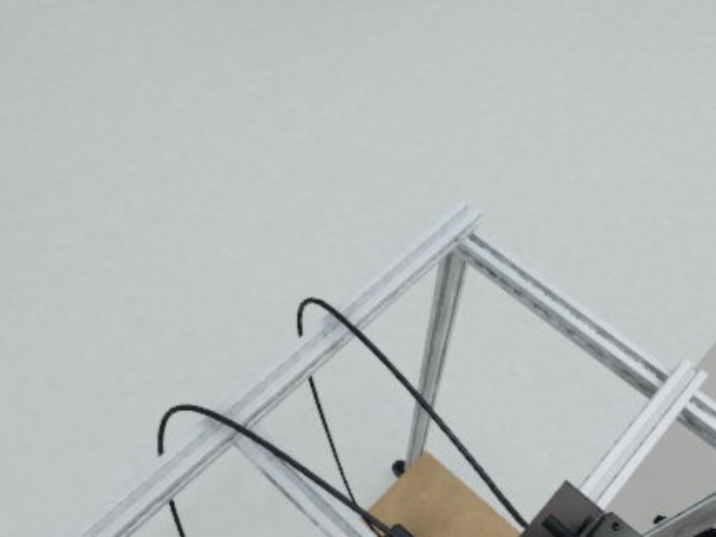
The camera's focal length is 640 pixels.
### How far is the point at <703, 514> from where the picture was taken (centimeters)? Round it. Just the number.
50

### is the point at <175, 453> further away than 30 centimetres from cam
Yes.

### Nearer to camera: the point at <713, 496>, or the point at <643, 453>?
point at <643, 453>

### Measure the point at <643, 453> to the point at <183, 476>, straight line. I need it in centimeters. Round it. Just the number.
30

